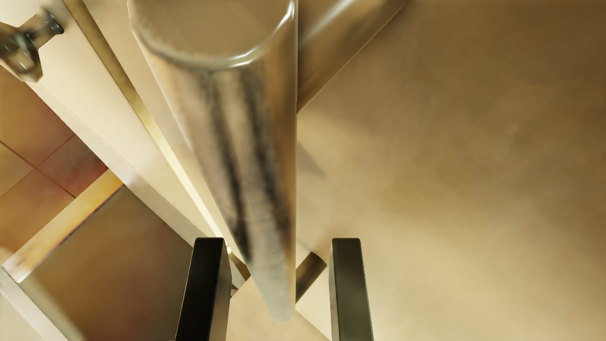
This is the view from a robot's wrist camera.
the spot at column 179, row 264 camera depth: 134.8 cm.
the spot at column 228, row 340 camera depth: 50.8 cm.
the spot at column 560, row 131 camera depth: 5.2 cm.
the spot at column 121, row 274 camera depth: 133.5 cm.
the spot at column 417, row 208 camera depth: 9.3 cm.
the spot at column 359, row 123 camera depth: 8.3 cm.
